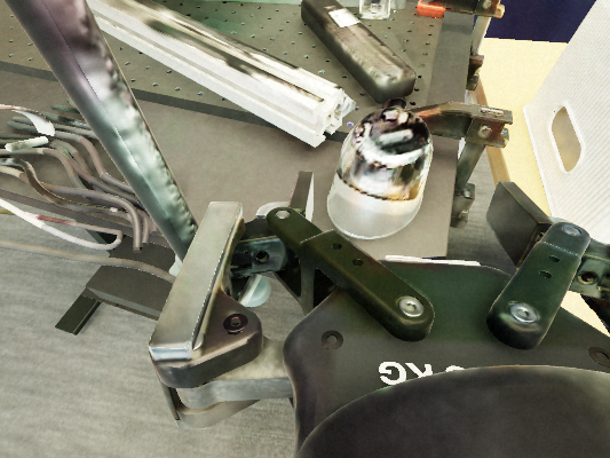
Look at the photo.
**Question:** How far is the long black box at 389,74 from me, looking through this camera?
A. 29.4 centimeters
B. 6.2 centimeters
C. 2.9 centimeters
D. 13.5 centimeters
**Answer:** A.

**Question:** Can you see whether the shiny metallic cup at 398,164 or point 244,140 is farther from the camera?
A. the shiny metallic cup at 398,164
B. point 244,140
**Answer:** B.

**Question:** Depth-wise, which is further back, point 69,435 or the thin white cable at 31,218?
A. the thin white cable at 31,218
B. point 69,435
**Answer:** B.

